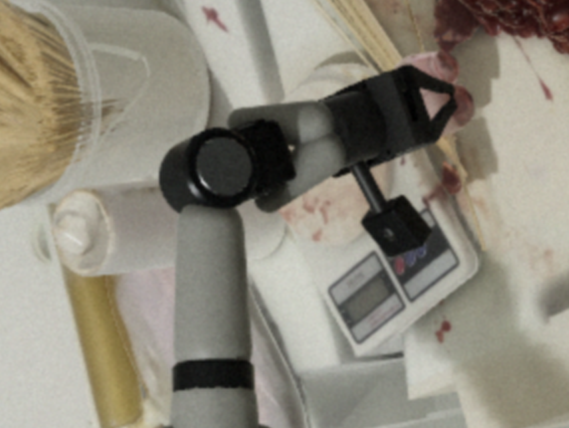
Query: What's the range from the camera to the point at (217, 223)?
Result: Its depth is about 223 cm.
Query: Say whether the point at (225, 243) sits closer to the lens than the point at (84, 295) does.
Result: yes
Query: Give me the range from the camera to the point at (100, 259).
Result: Looks like 250 cm.
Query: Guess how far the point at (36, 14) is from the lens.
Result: I'd estimate 261 cm.
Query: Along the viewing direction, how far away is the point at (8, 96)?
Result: 263 cm from the camera.
